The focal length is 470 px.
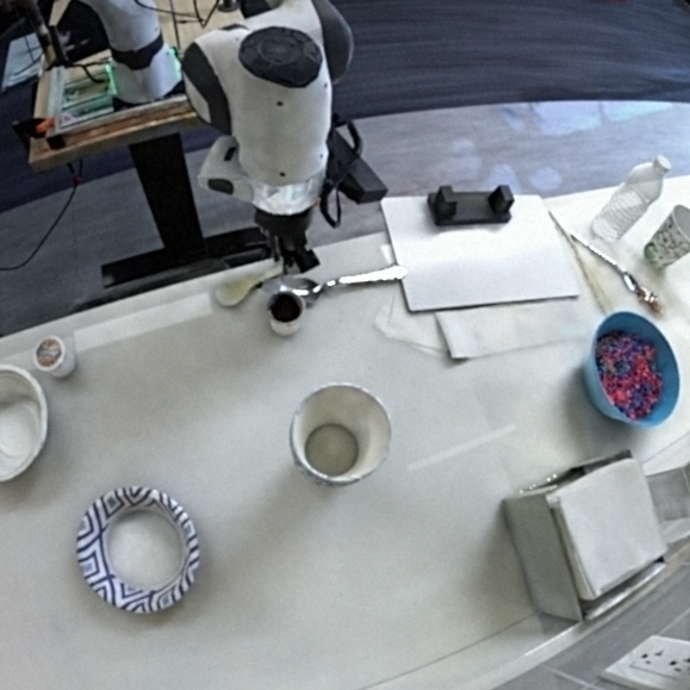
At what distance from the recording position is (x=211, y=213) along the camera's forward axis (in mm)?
1709

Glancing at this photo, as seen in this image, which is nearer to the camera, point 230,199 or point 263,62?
point 263,62

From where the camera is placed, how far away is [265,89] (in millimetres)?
322

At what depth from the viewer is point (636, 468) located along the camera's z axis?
0.47 m

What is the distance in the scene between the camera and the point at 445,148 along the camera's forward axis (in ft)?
6.50

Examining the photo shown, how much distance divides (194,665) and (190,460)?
10.23 inches

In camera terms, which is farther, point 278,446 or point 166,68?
point 166,68

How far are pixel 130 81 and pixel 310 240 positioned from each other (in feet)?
3.13

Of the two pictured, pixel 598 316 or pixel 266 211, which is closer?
pixel 266 211

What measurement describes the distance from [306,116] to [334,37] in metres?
0.13

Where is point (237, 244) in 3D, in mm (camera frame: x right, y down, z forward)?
(-345, -325, 1486)

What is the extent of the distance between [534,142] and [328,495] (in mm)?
2163

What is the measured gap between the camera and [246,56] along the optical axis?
0.32 m

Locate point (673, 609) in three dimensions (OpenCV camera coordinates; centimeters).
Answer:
(35.7, 27.7, 36.7)

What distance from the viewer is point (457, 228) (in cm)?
71.8

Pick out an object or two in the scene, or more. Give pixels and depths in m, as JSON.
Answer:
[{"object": "white board", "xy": [458, 281], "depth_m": 0.680}, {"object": "black holder", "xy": [446, 205], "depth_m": 0.682}, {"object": "blue patterned paper bowl", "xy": [135, 570], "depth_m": 0.488}, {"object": "stacked cup", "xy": [328, 427], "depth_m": 0.511}]

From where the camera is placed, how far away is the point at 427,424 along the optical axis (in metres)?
0.60

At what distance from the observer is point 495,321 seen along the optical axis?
670 millimetres
